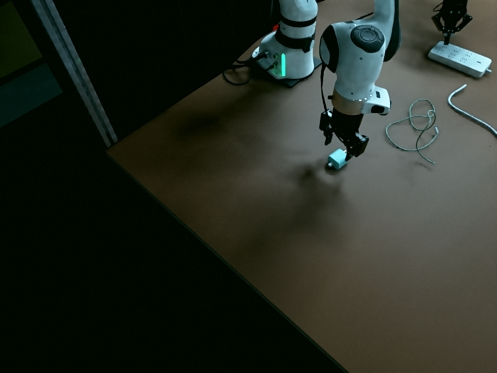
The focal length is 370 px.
what depth is the light teal phone charger near (338, 160) at
Tell me briefly. 40.1 inches or so.
Before I go further, how long is the white power strip near (478, 62)? Tell me briefly. 8.0 inches or so.
Using depth, how far is the white power strip near (478, 62) from the white charger cable near (418, 150)? Tell me briefly. Roughly 19.2 inches.
